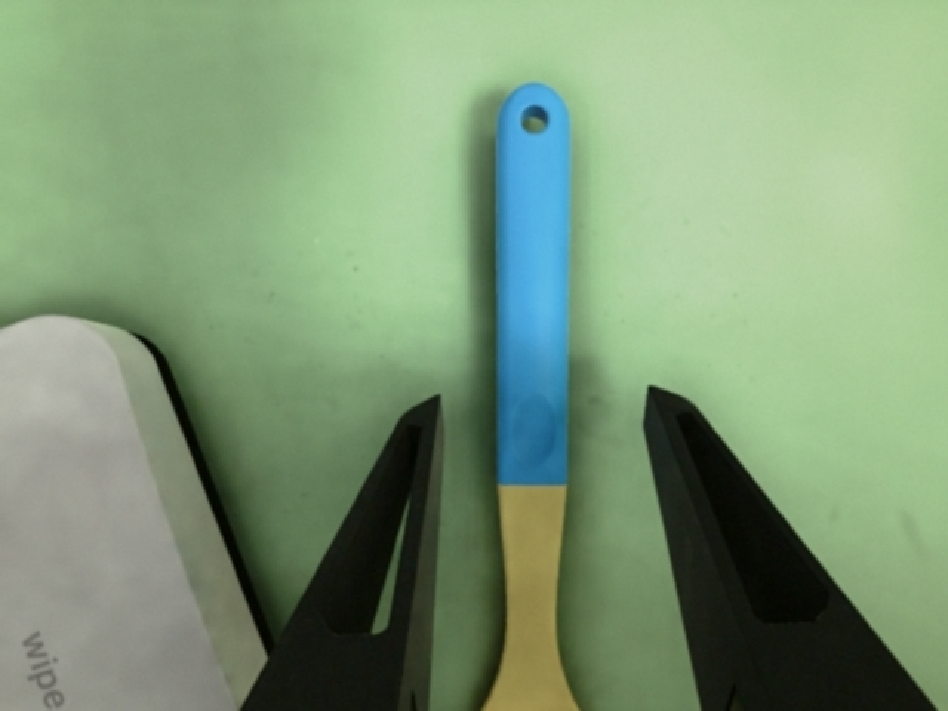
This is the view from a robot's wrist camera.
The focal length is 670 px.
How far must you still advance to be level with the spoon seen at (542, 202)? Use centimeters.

1.9

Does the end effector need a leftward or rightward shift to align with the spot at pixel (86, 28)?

left

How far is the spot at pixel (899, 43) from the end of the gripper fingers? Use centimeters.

10.6

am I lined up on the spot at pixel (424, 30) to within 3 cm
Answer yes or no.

no

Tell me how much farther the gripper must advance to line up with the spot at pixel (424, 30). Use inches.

2.2

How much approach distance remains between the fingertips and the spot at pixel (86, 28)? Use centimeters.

5.9

